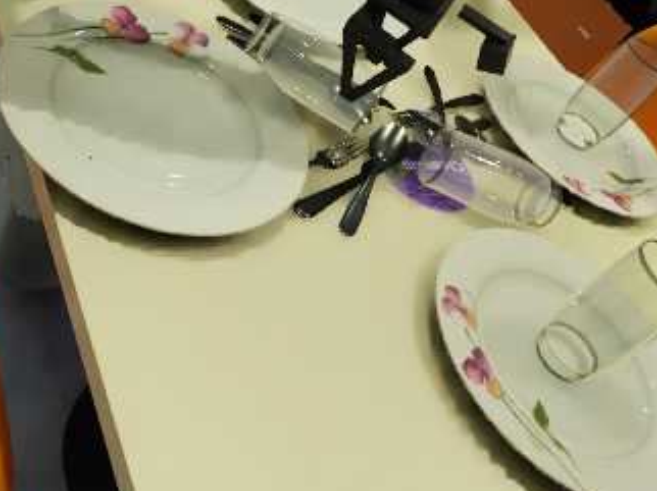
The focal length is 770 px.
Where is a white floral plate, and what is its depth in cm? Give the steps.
Location: (164, 149)
Opposite edges: (4, 44), (299, 192)
Span in pixels = sqrt((299 - 4)^2 + (192 - 44)^2) = 330 px
Actual span: about 26.8 cm
Distance = focal length * actual span / span in pixels = 770 * 26.8 / 330 = 62.5 cm
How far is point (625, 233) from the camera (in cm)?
89.2
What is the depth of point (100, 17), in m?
0.698
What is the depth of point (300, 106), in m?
0.779
